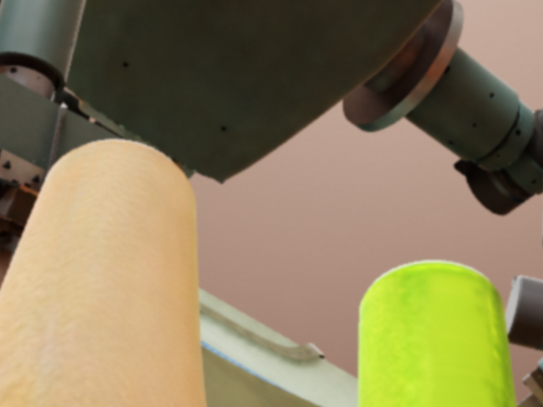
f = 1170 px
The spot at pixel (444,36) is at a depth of 1146 millimetres.
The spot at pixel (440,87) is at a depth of 1186 millimetres.
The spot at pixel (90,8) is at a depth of 1074 millimetres.
